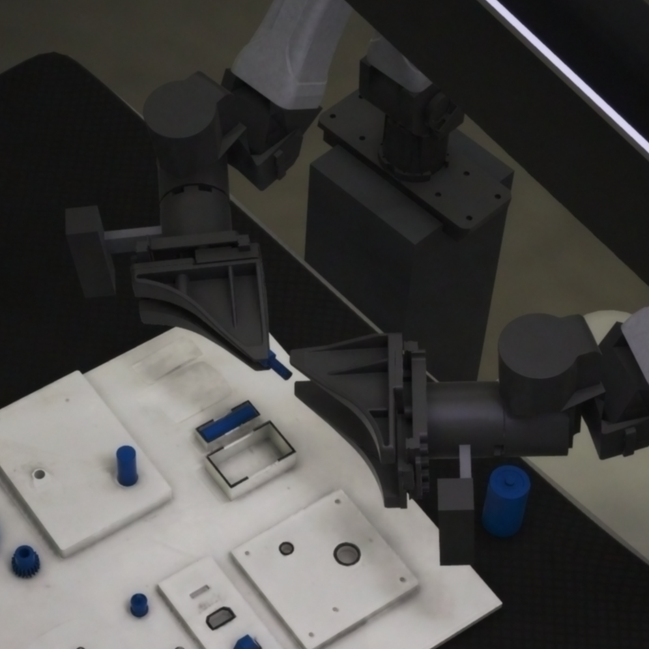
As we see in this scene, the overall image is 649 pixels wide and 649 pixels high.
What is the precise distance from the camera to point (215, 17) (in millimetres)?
3074

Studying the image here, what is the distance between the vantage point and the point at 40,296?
175.2 centimetres

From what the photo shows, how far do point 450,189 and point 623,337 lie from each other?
0.438 meters

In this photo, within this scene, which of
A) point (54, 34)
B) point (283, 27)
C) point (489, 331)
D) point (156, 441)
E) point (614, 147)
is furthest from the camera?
point (54, 34)

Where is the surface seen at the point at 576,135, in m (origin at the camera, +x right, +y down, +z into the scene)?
(0.115, -0.086, 0.887)

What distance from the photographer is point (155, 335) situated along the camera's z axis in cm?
173.0

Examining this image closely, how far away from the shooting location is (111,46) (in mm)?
3023

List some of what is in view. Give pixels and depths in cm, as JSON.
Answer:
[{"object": "blue peg", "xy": [128, 454], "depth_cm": 158.2}, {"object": "small blue toothed cylinder", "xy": [19, 563], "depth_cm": 155.1}, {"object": "light fixture", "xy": [517, 101], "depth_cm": 88.8}, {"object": "large blue cylinder", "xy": [514, 485], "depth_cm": 157.7}]

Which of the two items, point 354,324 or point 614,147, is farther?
point 354,324

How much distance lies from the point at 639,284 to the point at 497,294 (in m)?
0.207

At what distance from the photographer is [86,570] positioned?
1.569 metres

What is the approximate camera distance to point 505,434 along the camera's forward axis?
4.650ft

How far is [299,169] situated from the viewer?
9.445 feet

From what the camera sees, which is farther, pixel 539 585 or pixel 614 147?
pixel 539 585

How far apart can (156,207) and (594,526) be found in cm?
51.2

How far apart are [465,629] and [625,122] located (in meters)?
0.745

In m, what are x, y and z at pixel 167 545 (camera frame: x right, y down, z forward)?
(-0.128, 0.181, 1.587)

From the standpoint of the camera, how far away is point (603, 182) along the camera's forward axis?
88.6 cm
